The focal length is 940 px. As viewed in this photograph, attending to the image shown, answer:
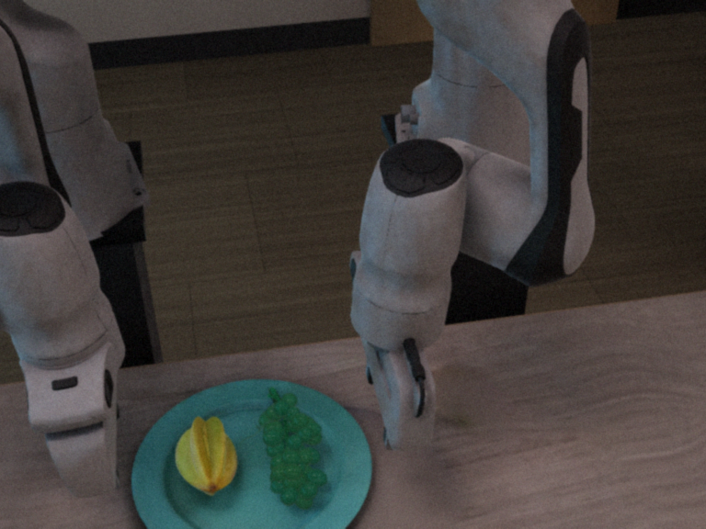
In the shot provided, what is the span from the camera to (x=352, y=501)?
931mm

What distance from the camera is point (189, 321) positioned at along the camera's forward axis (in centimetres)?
228.6

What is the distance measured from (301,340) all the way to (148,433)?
1.237 meters

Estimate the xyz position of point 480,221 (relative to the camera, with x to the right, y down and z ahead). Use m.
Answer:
(0.112, -0.038, 0.831)

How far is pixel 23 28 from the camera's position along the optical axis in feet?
3.113

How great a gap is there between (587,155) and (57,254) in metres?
0.442

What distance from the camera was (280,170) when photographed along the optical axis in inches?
111.18

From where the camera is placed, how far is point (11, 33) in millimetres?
727

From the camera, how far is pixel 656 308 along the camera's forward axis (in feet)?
3.878

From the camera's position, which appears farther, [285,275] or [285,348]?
[285,275]

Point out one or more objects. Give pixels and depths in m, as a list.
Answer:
- green grapes (292, 485): 0.913 m
- yellow star fruit (199, 451): 0.910 m

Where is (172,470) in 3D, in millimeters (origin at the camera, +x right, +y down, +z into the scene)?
(-187, 214, 971)

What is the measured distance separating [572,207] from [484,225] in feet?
0.252

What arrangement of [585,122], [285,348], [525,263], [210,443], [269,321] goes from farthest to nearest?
[269,321], [285,348], [210,443], [525,263], [585,122]

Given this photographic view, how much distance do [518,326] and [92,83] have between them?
1.888ft

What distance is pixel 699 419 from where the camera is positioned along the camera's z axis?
3.401 feet

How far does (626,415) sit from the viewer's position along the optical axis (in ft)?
3.415
